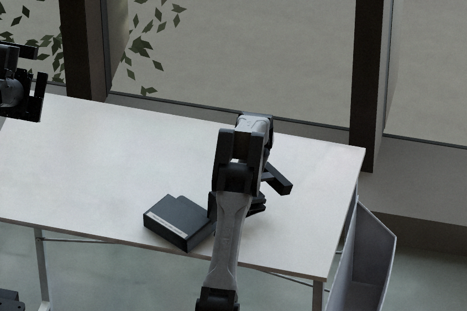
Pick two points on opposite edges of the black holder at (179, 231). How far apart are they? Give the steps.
True span ≈ 13.1 cm
Edges: (154, 204), (206, 237)
Span in the image = √((206 − 154)² + (237 − 204)²) = 62 px
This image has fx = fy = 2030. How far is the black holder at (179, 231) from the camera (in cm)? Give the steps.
Depth = focal length × true span ÷ span in the image = 2030 × 13.1 ÷ 62 = 428.9 cm
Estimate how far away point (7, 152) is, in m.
4.467
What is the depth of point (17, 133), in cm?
450.7
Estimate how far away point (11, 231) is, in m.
5.343
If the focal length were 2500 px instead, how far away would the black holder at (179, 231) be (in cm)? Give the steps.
Depth = focal length × true span ÷ span in the image = 2500 × 13.1 ÷ 62 = 528.2 cm
